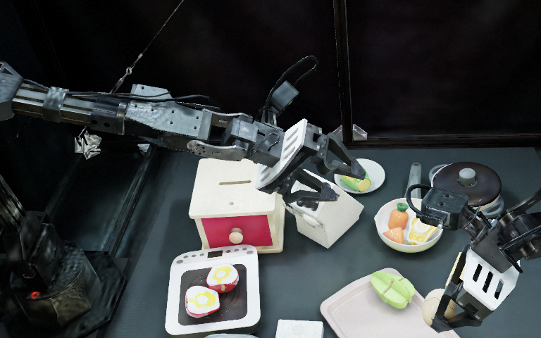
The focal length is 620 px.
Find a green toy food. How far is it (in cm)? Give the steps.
Pixel: (404, 293)
Edges: (392, 305), (409, 281)
Apparent size = √((409 − 392)² + (305 − 281)²) = 29 px
Physical size ≈ 4.7 cm
Distance = focal length × physical size ÷ apparent size = 620 × 4.7 ÷ 29 = 100.5 cm
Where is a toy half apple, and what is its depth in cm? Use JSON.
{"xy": [228, 276], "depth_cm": 100.4}
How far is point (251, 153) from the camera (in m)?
0.807
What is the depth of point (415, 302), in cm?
98.5
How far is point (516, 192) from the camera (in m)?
1.138
